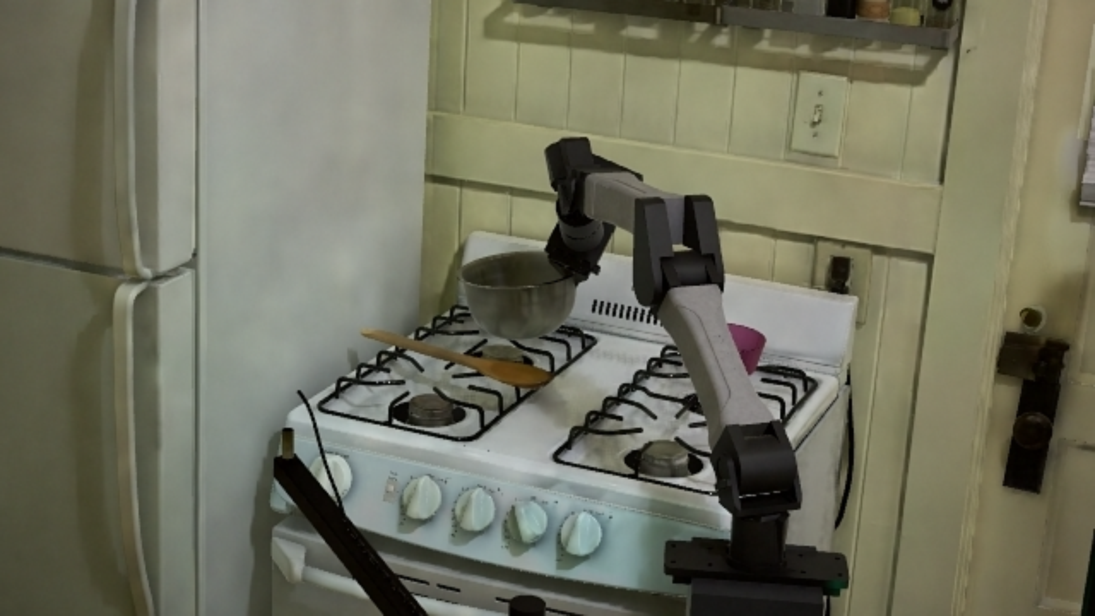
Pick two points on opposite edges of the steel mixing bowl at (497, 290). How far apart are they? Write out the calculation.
Real size: about 14.9 cm
Edges: (469, 307), (572, 281)
Apparent size = sqrt((572 - 469)^2 + (307 - 281)^2) = 106 px
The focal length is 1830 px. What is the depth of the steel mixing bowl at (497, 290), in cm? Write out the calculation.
Distance from the camera = focal length * real size / apparent size = 1830 * 14.9 / 106 = 257.2 cm
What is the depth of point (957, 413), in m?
2.630
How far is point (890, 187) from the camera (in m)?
2.567
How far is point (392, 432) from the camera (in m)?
2.319
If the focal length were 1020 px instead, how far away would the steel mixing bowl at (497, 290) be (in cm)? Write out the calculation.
Distance from the camera = focal length * real size / apparent size = 1020 * 14.9 / 106 = 143.4 cm
